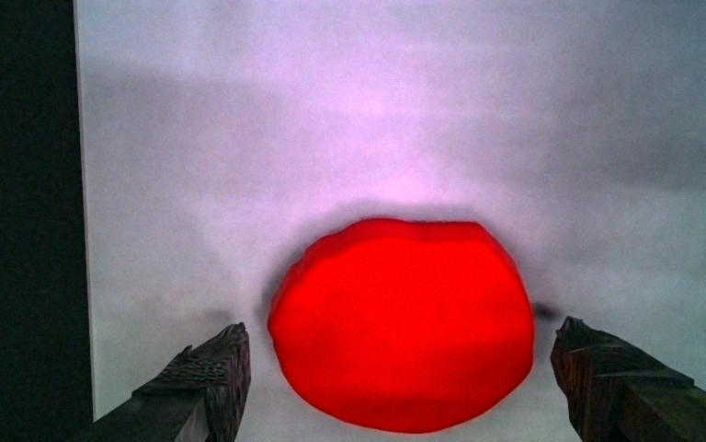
Question: To get my fingers lined up with the spot at pixel [563, 203], which way and how far do I move sideways? Reply in plain English.
Answer: Just about 32mm to the right.

Question: To get my fingers lined up with the spot at pixel [272, 186], which way and how far do I move sideways? Reply in plain English.
Answer: Just about 26mm to the left.

Question: To get my fingers lined up with the spot at pixel [699, 276], which way and how far do I move sideways? Reply in plain English.
Answer: Just about 63mm to the right.

Question: How far ahead of your fingertips is the spot at pixel [563, 203], counting only the way the gripper faces? Reply in plain English.
Answer: Approximately 8mm.

